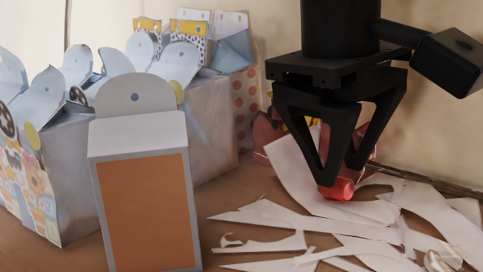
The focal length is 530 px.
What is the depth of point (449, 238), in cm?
36.0
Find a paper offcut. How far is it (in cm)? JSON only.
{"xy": [310, 199], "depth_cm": 44.2}
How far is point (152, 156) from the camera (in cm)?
33.1
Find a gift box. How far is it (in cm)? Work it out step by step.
Location: (156, 147)
Endpoints: (91, 181), (191, 169)
Apparent size = √((191 - 91)² + (181 - 169)²) = 101 px
Actual size ≈ 6.2 cm
Distance from the camera = focal length · actual size / apparent size = 530 · 6.2 / 101 = 32.5 cm
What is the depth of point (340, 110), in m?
0.360
